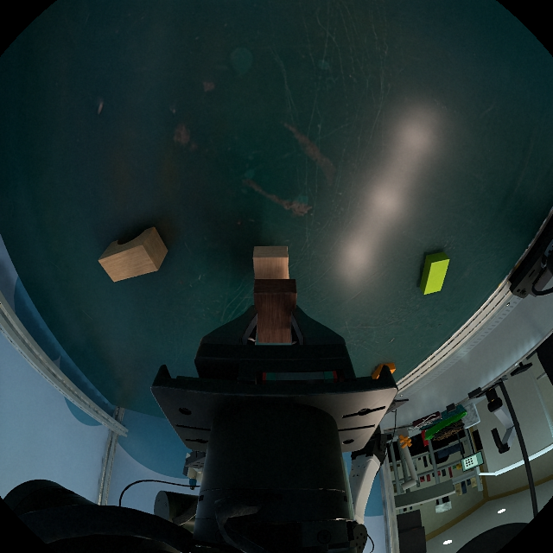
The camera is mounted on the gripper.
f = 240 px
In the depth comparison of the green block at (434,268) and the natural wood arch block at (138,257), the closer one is the natural wood arch block.
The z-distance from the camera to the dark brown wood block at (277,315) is 16.9 cm.
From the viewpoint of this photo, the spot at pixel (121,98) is 11.9 cm away.
